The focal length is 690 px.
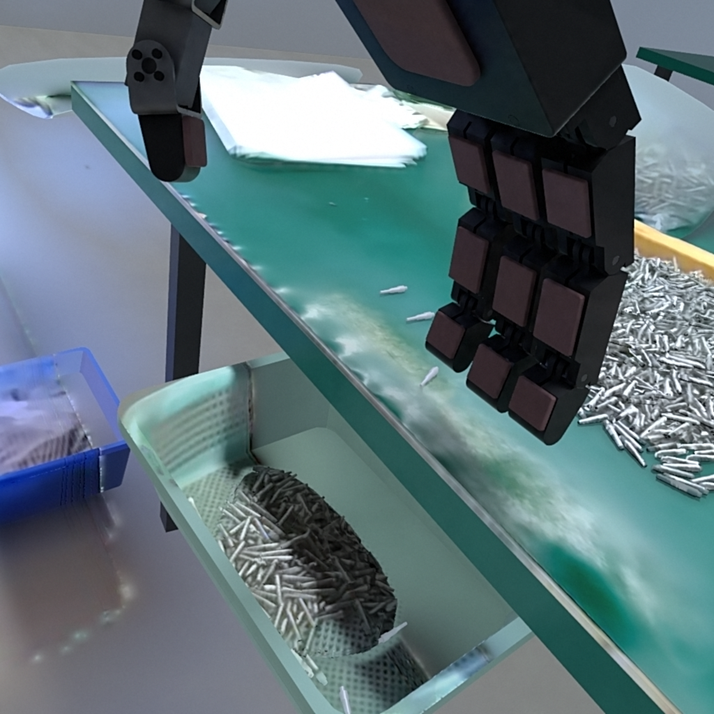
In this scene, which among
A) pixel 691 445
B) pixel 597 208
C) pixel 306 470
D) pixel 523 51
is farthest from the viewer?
pixel 306 470

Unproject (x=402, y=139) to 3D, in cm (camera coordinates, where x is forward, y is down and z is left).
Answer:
(84.3, -26.7, -5.6)

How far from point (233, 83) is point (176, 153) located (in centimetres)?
68.9

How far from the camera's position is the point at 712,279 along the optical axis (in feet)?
2.184

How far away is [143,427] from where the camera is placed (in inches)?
19.85

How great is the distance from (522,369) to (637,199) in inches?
20.52

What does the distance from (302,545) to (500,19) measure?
1.260 feet

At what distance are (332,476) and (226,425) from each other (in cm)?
9.8

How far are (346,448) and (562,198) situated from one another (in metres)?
0.367

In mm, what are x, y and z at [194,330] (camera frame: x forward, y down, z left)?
(1016, -39, 240)

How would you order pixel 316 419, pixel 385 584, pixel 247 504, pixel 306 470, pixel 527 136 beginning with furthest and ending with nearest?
pixel 316 419 > pixel 306 470 > pixel 247 504 > pixel 385 584 > pixel 527 136

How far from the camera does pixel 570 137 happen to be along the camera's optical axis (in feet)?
0.883

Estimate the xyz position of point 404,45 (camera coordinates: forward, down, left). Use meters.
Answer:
(0.260, -0.118, -0.018)

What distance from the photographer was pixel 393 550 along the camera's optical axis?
1.707 ft

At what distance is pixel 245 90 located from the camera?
35.14 inches

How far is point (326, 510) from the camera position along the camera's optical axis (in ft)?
1.734

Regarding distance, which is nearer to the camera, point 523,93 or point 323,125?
point 523,93

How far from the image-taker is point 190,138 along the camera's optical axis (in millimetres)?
287

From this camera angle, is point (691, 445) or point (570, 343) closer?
point (570, 343)

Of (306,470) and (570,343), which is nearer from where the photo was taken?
(570,343)

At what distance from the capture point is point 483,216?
360 millimetres

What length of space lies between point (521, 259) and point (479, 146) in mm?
58

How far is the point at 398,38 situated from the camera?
0.846ft
